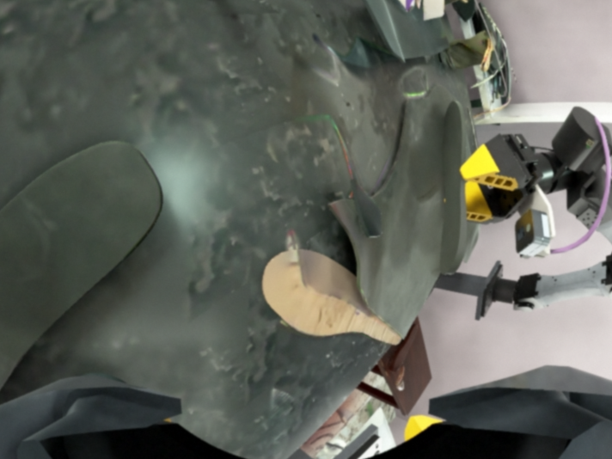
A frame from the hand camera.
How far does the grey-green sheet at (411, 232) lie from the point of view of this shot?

Approx. 12.8 inches

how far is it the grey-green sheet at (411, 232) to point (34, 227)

Approx. 13.4 inches

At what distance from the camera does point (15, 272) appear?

Approx. 3.5 inches

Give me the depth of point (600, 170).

Approx. 9.8 inches

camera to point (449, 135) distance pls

Approx. 13.3 inches

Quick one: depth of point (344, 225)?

Approx. 8.4 inches

